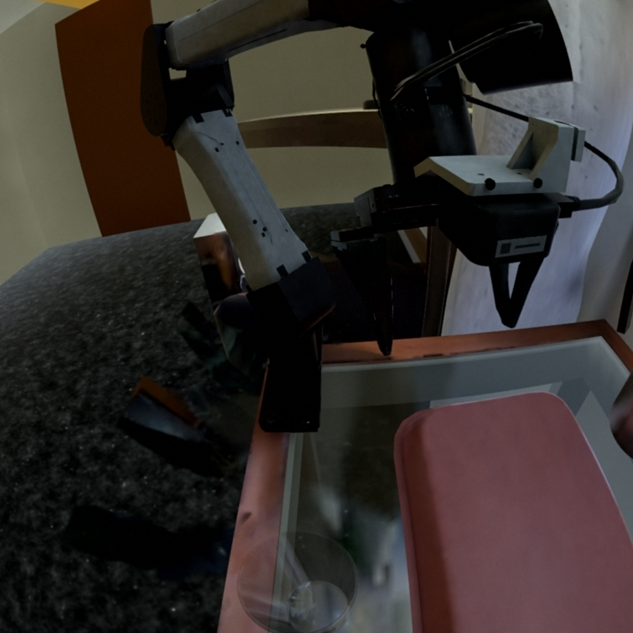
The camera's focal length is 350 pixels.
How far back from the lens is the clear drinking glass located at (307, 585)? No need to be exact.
9 in, roughly.
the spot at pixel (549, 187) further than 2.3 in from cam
Yes.
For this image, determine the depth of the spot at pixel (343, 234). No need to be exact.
It's about 7 in away.
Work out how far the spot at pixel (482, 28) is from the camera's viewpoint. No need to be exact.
Roughly 5 in.
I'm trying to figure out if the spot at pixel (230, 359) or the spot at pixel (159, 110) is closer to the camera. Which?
The spot at pixel (159, 110) is the nearer one.
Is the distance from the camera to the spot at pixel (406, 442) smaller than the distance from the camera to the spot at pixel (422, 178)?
No.
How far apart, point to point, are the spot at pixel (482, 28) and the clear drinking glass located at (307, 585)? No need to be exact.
About 16 in apart.
